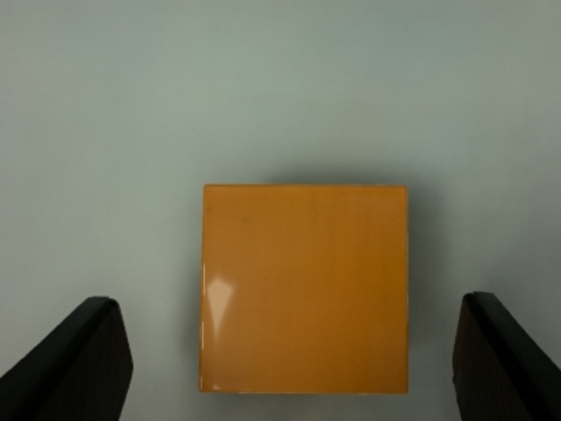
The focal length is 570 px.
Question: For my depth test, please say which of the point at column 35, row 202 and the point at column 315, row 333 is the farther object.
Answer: the point at column 35, row 202

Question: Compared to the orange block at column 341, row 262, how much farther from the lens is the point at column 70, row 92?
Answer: 1.8 inches

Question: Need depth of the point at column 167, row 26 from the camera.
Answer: 6.0 inches

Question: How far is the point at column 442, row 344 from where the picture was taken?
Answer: 5.7 inches

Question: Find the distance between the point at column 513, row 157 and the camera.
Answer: 5.7 inches

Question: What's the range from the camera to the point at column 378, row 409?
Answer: 5.7 inches

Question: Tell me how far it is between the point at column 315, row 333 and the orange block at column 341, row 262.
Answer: 0.6 inches

